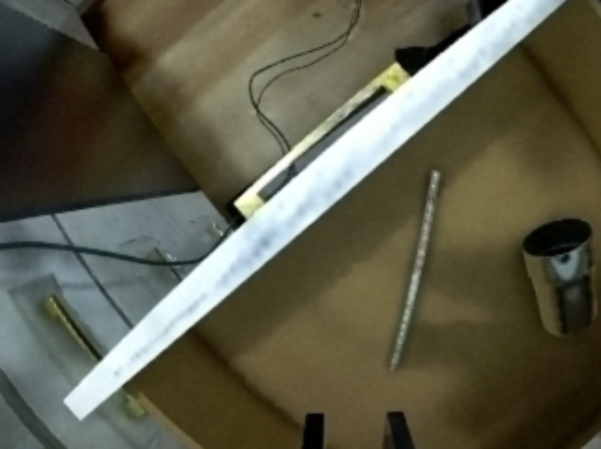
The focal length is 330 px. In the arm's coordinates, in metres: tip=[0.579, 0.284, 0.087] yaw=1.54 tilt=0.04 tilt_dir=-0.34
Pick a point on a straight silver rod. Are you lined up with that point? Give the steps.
Straight silver rod: at (405, 322)
Where the gripper would land: (345, 288)
Gap right in the image ≈ 0.055 m
Gap up in the image ≈ -0.032 m
Image right, in the arm's axes = (cos(yaw), sin(yaw)) = (cos(1.54), sin(1.54)) = (0.031, 1.000)
Image up, in the arm's axes = (-sin(yaw), cos(yaw)) = (-1.000, 0.031)
Move = gap right × image right + gap up × image up = 0.055 × (0.031, 1.000) + (-0.032) × (-1.000, 0.031) = (0.034, 0.054) m
Target = tip + move = (0.579, 0.284) + (0.034, 0.054) = (0.613, 0.338) m
Length of the move = √(0.034² + 0.054²) = 0.064 m
Lined up (within 0.02 m)? 0.064 ≥ 0.02, so no
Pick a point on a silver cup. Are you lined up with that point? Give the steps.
Silver cup: at (566, 298)
Where the gripper would land: (345, 288)
Gap right in the image ≈ 0.189 m
Gap up in the image ≈ -0.002 m
Image right, in the arm's axes = (cos(yaw), sin(yaw)) = (cos(1.54), sin(1.54)) = (0.031, 1.000)
Image up, in the arm's axes = (-sin(yaw), cos(yaw)) = (-1.000, 0.031)
Move = gap right × image right + gap up × image up = 0.189 × (0.031, 1.000) + (-0.002) × (-1.000, 0.031) = (0.008, 0.189) m
Target = tip + move = (0.579, 0.284) + (0.008, 0.189) = (0.587, 0.473) m
Length of the move = √(0.008² + 0.189²) = 0.189 m
Lined up (within 0.02 m)? 0.189 ≥ 0.02, so no
